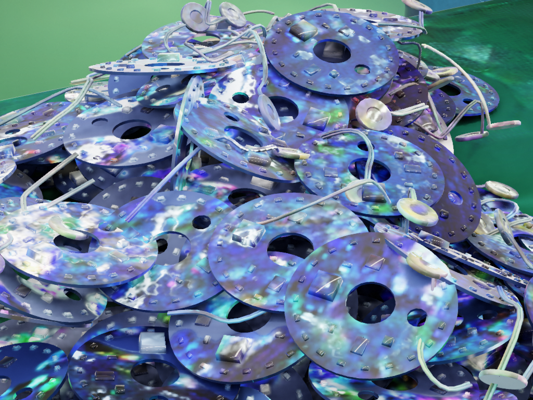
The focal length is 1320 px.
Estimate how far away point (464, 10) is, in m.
0.76
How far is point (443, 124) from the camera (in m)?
0.56
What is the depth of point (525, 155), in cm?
61.7
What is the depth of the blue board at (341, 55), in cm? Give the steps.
Real size ≈ 5.5 cm
Opposite edges: (265, 40), (398, 67)
Size in the image = sqrt((398 - 265)^2 + (67 - 40)^2) = 136 px
Distance = focal length * real size / size in the image = 1320 * 5.5 / 136 = 53.4 cm
